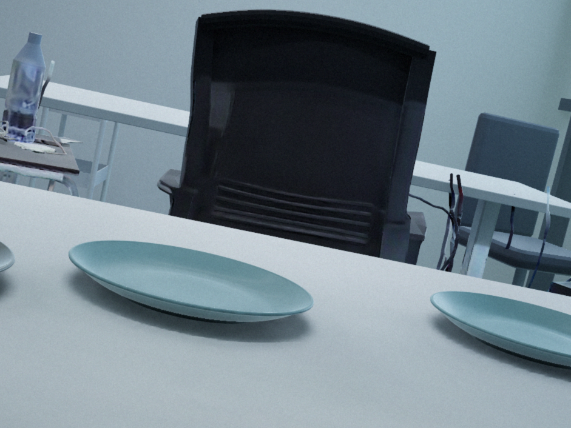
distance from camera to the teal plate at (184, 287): 0.73 m
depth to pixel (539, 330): 0.86 m
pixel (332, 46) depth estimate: 1.87 m
